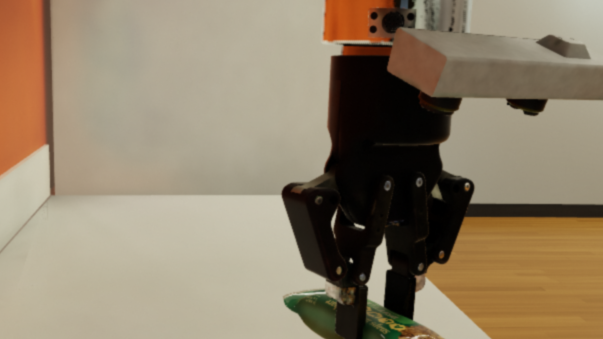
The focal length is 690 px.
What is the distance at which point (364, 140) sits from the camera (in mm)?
402

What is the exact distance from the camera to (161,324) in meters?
0.760

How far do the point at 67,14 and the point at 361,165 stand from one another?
118.6 centimetres

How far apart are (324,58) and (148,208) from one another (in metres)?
0.519

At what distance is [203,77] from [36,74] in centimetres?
35.7

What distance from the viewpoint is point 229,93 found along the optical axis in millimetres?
1502

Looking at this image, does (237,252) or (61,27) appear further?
(61,27)

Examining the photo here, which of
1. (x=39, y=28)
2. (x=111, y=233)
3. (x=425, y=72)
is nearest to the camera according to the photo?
(x=425, y=72)

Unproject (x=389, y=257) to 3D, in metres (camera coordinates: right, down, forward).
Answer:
(0.057, 0.058, 0.456)

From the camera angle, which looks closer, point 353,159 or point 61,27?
point 353,159

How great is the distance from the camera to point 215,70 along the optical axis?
148.8cm

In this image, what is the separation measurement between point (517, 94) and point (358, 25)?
9.4cm

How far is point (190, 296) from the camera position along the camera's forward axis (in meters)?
0.850

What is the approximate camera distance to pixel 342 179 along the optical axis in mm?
399

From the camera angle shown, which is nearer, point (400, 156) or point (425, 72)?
point (425, 72)

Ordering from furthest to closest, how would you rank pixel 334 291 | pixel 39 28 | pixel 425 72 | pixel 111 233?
1. pixel 39 28
2. pixel 111 233
3. pixel 334 291
4. pixel 425 72

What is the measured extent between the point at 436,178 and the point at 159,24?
44.42 inches

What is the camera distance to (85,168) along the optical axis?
1.477 metres

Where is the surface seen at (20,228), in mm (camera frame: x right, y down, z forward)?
(-468, 98, 1121)

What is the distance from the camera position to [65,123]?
145.4 centimetres

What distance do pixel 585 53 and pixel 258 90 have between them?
3.851 feet

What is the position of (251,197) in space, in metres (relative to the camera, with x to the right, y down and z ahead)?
(-0.105, 0.059, 1.435)

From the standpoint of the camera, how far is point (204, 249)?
1.051 m
